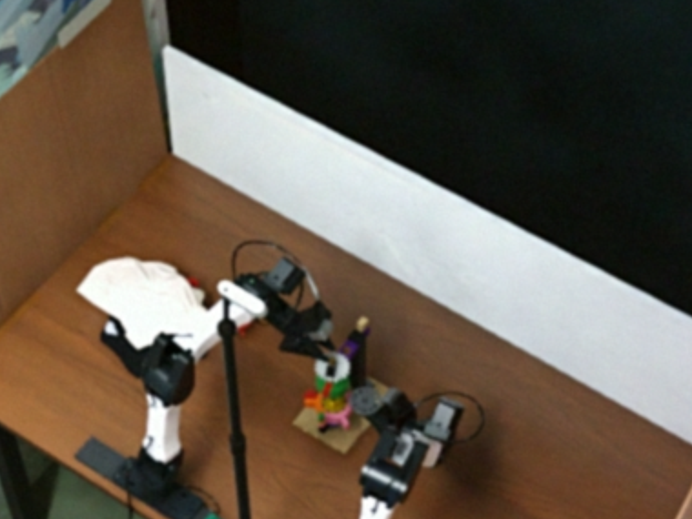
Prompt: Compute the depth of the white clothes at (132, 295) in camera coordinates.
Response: 3.62 metres

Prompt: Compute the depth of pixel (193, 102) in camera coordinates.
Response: 3.79 metres

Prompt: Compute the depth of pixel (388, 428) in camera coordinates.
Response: 3.04 metres

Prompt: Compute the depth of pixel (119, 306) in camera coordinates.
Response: 3.62 metres

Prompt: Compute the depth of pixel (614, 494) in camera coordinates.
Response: 3.42 metres

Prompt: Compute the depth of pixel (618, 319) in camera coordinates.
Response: 3.36 metres

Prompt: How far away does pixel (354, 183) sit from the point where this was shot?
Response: 3.61 metres

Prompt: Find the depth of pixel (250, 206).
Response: 3.90 metres

